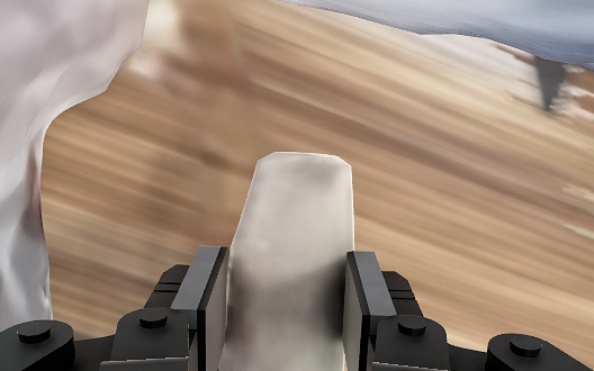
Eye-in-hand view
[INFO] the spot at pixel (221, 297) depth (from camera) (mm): 143
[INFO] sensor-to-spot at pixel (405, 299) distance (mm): 138
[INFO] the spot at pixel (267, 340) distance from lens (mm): 150
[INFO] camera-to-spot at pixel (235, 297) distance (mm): 151
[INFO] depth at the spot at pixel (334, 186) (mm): 148
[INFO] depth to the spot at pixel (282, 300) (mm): 148
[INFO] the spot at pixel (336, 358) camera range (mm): 155
